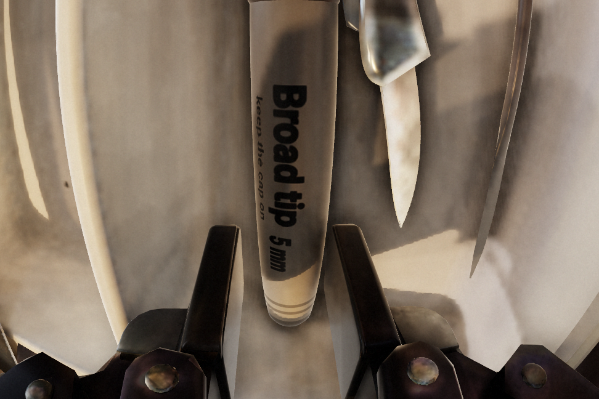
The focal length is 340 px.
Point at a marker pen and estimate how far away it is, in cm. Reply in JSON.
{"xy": [284, 98], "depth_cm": 6.4}
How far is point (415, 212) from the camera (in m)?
0.086
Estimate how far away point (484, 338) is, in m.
0.077
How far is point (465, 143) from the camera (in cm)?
7.6
